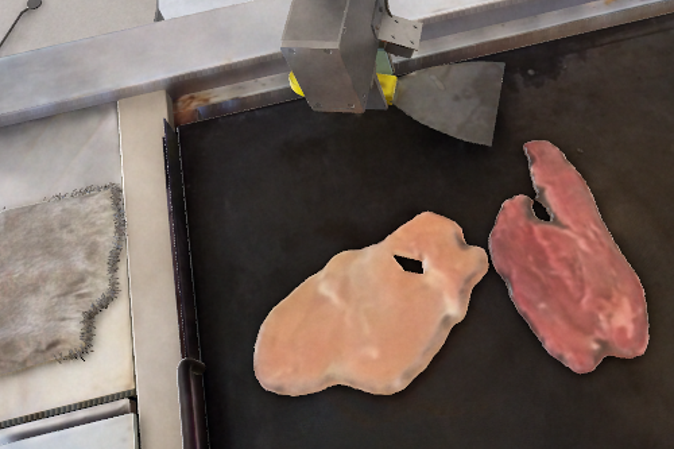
- How far does the camera sit from the pink raw chicken fillet? Answer in a sentence.
- Relative to the camera, the pink raw chicken fillet sits at a depth of 24 in.
- Can you estimate how wide the pink raw chicken fillet actually is? Answer in a sentence.
- Edge to edge, the pink raw chicken fillet spans 5 in.
- In three-dimensional space, how far apart are the red raw beef slice at (549, 277) and the pink raw chicken fillet at (371, 320)? Answer in a sentence.
- The estimated distance from the pink raw chicken fillet at (371, 320) to the red raw beef slice at (549, 277) is 6 in.
- The pink raw chicken fillet — real length? Answer in a sentence.
- The actual length of the pink raw chicken fillet is close to 8 in.
